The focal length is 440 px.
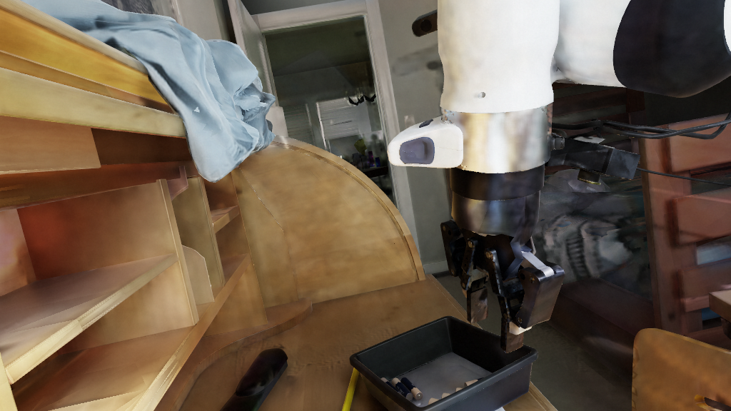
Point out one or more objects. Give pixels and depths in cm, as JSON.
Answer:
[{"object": "dark stapler", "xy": [263, 384], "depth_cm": 61.6}]

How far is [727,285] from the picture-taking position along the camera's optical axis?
4.162ft

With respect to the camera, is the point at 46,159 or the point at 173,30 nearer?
the point at 46,159

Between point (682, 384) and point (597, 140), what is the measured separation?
32.7 centimetres

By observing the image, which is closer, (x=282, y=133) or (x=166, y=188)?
(x=166, y=188)

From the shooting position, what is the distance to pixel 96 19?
1.142 ft

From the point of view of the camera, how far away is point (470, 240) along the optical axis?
40.7cm

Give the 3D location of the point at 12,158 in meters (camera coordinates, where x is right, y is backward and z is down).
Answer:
(-0.194, -0.245, -0.026)

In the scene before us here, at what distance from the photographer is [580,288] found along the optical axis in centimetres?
177.8

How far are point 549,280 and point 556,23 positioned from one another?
0.189m

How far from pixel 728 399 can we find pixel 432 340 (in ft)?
1.072

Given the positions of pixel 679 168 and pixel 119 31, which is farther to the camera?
pixel 679 168

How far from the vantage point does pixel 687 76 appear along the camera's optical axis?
0.921 feet

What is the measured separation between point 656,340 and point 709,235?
94.2cm

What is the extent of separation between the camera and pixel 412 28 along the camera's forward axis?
0.807m

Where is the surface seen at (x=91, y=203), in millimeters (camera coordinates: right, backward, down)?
(-277, -451, -3)

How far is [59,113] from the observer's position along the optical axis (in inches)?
7.57

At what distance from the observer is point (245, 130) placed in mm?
432
